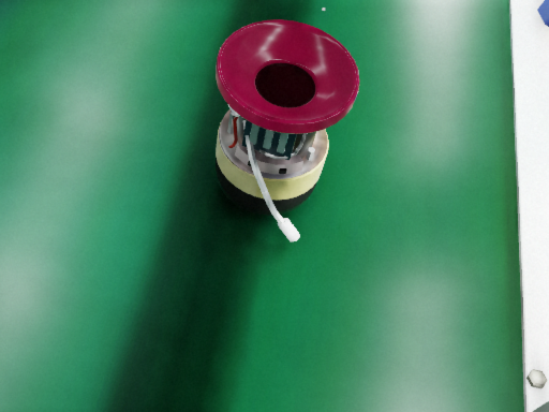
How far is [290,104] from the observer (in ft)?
1.20

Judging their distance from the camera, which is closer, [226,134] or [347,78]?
[347,78]

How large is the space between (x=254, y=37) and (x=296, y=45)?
0.079 feet

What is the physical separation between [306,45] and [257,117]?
0.07 metres

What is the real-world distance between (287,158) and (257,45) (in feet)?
0.21

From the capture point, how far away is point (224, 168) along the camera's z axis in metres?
0.40

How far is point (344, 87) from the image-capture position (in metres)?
0.37

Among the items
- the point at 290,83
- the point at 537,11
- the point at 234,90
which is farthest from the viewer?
the point at 537,11

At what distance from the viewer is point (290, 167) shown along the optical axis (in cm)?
38.8

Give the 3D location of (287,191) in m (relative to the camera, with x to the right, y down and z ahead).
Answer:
(0.008, -0.008, 0.400)

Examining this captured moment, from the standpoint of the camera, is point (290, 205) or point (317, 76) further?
point (290, 205)

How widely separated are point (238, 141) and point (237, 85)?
0.05m

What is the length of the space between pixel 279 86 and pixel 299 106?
1.9cm

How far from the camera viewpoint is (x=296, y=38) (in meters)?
0.38

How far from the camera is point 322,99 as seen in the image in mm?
366

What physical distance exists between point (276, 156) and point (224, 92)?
0.164 feet

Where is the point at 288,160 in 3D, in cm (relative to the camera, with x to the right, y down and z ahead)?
(0.8, -2.6, 38.7)

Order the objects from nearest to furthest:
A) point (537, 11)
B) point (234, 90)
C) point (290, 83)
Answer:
point (234, 90), point (290, 83), point (537, 11)

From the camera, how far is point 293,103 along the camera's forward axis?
367 millimetres

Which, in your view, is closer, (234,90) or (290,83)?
(234,90)

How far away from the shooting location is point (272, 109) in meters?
0.36

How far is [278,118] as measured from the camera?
1.121 feet

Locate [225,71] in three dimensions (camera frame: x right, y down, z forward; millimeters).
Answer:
(-25, -70, 358)
